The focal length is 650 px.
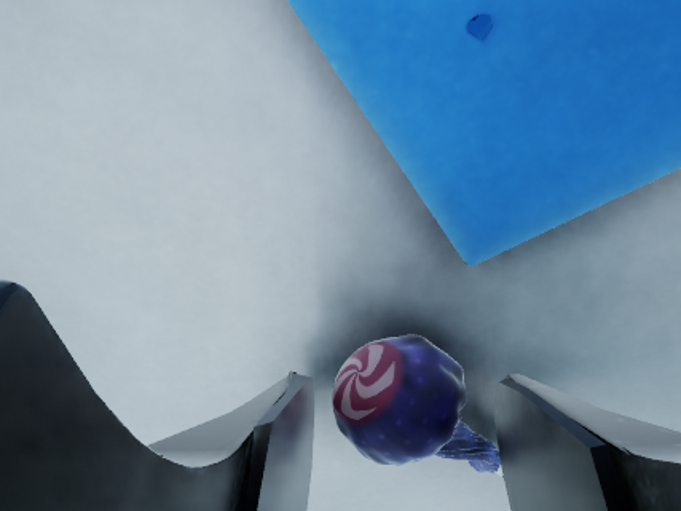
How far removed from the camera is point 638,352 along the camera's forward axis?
143 millimetres

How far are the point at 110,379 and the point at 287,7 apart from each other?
0.320 feet

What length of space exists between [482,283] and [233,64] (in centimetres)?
6.5

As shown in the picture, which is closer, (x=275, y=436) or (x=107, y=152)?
(x=275, y=436)

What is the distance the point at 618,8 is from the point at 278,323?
0.295 ft

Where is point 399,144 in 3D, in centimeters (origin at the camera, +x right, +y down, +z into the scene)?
(1.0, -1.8, 10.6)

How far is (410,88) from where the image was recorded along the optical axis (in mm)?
101

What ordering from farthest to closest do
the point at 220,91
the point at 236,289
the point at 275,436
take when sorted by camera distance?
the point at 236,289 → the point at 220,91 → the point at 275,436

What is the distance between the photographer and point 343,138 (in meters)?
0.118

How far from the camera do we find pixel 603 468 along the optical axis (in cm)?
7.8

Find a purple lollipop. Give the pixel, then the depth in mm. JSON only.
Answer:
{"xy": [405, 400], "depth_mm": 124}

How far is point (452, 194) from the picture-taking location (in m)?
0.111

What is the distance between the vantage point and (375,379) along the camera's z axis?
128mm

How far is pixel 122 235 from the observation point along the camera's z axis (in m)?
0.133

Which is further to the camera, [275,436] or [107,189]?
[107,189]

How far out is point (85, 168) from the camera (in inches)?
4.91

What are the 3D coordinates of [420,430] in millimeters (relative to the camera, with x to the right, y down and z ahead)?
(15, 33, 124)

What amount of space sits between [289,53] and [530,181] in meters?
0.046
